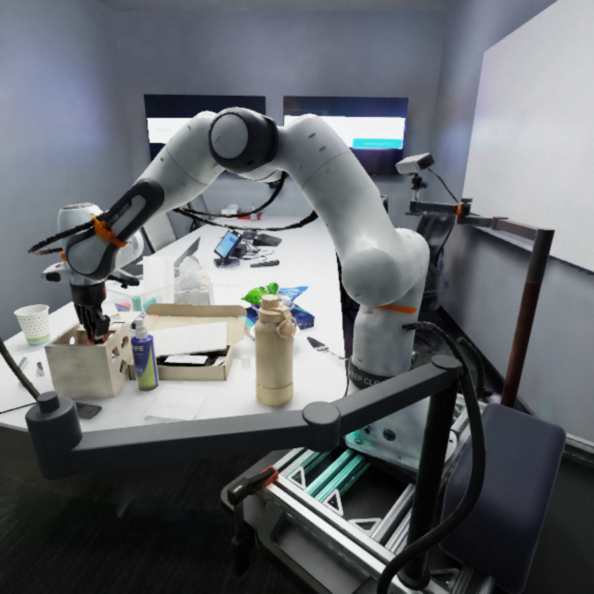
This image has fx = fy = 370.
measured depth of the black cord at (478,473) - 0.346 m
measured depth of the surface at (374,458) - 0.669 m
measured depth of the tan water bottle at (280,392) - 0.880 m
